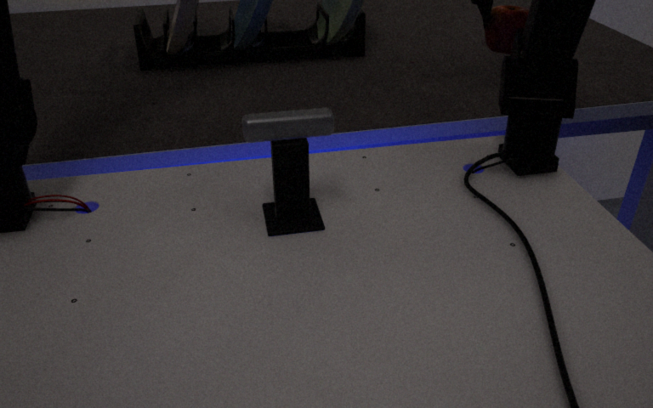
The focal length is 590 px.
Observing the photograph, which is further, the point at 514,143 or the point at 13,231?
the point at 514,143

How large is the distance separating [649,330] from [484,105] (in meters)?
0.469

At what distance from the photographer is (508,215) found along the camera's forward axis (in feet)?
2.090

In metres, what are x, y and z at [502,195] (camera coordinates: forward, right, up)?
(0.672, 0.201, 0.010)

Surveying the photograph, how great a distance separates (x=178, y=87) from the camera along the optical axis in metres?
0.950

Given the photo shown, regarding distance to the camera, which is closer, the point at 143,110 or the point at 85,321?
the point at 85,321

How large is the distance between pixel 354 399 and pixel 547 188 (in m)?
0.381

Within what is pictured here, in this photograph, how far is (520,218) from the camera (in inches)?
24.91

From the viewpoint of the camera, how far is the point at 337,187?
0.688m

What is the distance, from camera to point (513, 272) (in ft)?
1.824

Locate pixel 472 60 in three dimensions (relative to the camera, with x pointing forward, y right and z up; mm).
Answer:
(1054, 262, 257)

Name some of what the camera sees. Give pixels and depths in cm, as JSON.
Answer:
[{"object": "off-white plate", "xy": [183, 22], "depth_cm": 94.7}, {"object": "black plate rack", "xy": [157, 57], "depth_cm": 100.6}]

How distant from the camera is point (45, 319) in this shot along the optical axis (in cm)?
50.6

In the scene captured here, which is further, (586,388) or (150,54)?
(150,54)

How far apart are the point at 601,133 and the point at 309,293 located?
2.200 ft

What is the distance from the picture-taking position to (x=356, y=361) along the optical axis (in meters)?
0.464

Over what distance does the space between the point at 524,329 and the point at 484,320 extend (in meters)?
0.033

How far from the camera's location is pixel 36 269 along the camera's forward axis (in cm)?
56.3
